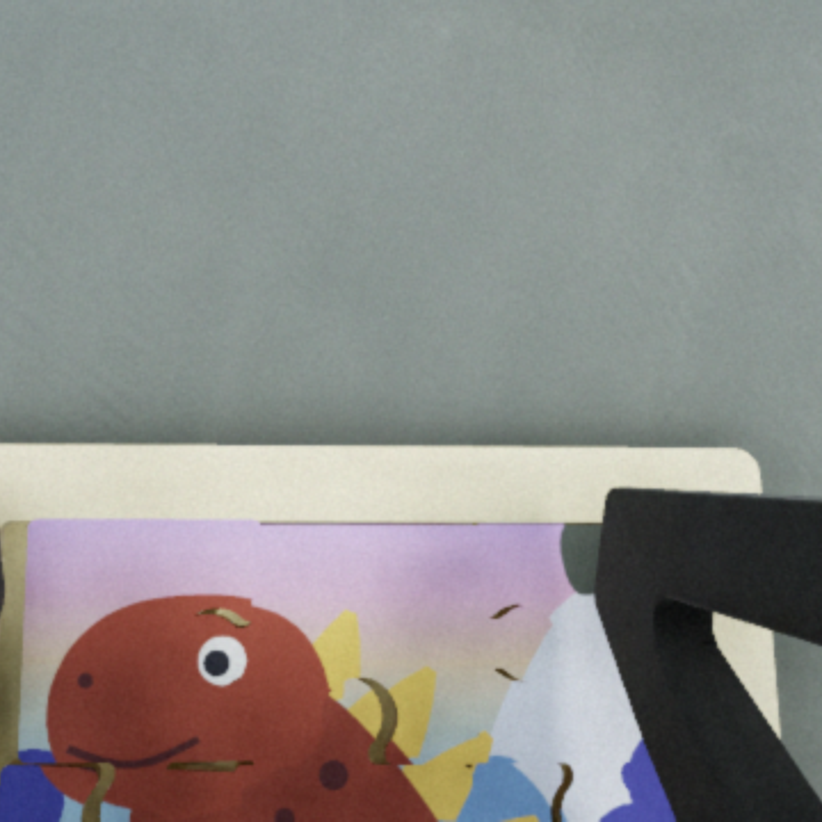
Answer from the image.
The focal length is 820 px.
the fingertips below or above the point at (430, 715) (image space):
above
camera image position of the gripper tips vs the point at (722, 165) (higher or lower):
lower
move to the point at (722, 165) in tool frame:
0.063 m right, then 0.040 m up, then 0.043 m forward
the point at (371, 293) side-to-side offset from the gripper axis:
0.010 m right
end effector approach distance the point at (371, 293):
0.032 m
